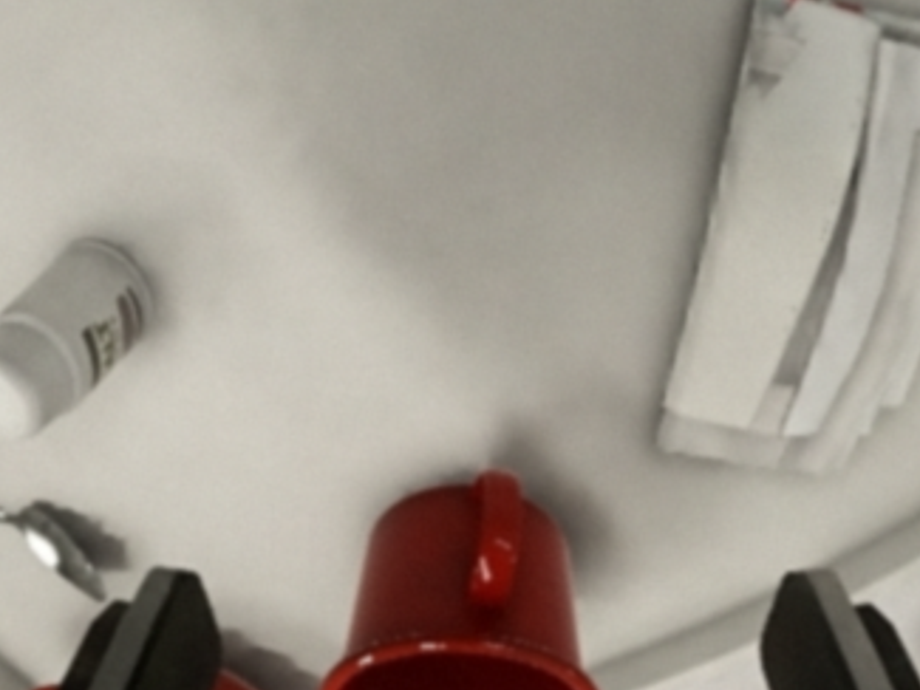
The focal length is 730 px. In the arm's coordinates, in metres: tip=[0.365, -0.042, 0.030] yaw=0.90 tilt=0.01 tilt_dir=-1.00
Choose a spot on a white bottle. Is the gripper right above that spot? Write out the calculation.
White bottle: pixel (75, 303)
Going straight down, the gripper lands at: (495, 255)
Gap right in the image ≈ -0.126 m
Gap up in the image ≈ -0.002 m
Image right, in the arm's axes = (cos(yaw), sin(yaw)) = (cos(0.90), sin(0.90)) = (0.622, 0.783)
Image up, in the arm's axes = (-sin(yaw), cos(yaw)) = (-0.783, 0.622)
Move = gap right * image right + gap up * image up = -0.126 * (0.622, 0.783) + (-0.002) * (-0.783, 0.622) = (-0.077, -0.100) m
Target = tip + move = (0.365, -0.042) + (-0.077, -0.100) = (0.288, -0.142) m
Length of the move = sqrt((-0.077)^2 + (-0.100)^2) = 0.126 m
Lined up (within 0.02 m)? 0.126 >= 0.02, so no
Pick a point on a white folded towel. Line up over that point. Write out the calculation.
White folded towel: pixel (884, 168)
Going straight down, the gripper lands at: (495, 255)
Gap right in the image ≈ 0.119 m
Gap up in the image ≈ 0.035 m
Image right, in the arm's axes = (cos(yaw), sin(yaw)) = (cos(0.90), sin(0.90)) = (0.622, 0.783)
Image up, in the arm's axes = (-sin(yaw), cos(yaw)) = (-0.783, 0.622)
Move = gap right * image right + gap up * image up = 0.119 * (0.622, 0.783) + 0.035 * (-0.783, 0.622) = (0.047, 0.115) m
Target = tip + move = (0.365, -0.042) + (0.047, 0.115) = (0.412, 0.073) m
Length of the move = sqrt(0.047^2 + 0.115^2) = 0.124 m
Lined up to begin with (within 0.02 m)? 0.124 >= 0.02, so no
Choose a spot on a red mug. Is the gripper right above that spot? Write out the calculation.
Red mug: pixel (485, 586)
Going straight down, the gripper lands at: (495, 255)
Gap right in the image ≈ -0.003 m
Gap up in the image ≈ -0.080 m
Image right, in the arm's axes = (cos(yaw), sin(yaw)) = (cos(0.90), sin(0.90)) = (0.622, 0.783)
Image up, in the arm's axes = (-sin(yaw), cos(yaw)) = (-0.783, 0.622)
Move = gap right * image right + gap up * image up = -0.003 * (0.622, 0.783) + (-0.080) * (-0.783, 0.622) = (0.061, -0.052) m
Target = tip + move = (0.365, -0.042) + (0.061, -0.052) = (0.426, -0.094) m
Length of the move = sqrt(0.061^2 + (-0.052)^2) = 0.080 m
Lined up (within 0.02 m)? 0.080 >= 0.02, so no
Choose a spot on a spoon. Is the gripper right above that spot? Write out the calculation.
Spoon: pixel (69, 558)
Going straight down, the gripper lands at: (495, 255)
Gap right in the image ≈ -0.198 m
Gap up in the image ≈ -0.151 m
Image right, in the arm's axes = (cos(yaw), sin(yaw)) = (cos(0.90), sin(0.90)) = (0.622, 0.783)
Image up, in the arm's axes = (-sin(yaw), cos(yaw)) = (-0.783, 0.622)
Move = gap right * image right + gap up * image up = -0.198 * (0.622, 0.783) + (-0.151) * (-0.783, 0.622) = (-0.005, -0.249) m
Target = tip + move = (0.365, -0.042) + (-0.005, -0.249) = (0.360, -0.291) m
Length of the move = sqrt((-0.005)^2 + (-0.249)^2) = 0.249 m
Lined up (within 0.02 m)? 0.249 >= 0.02, so no
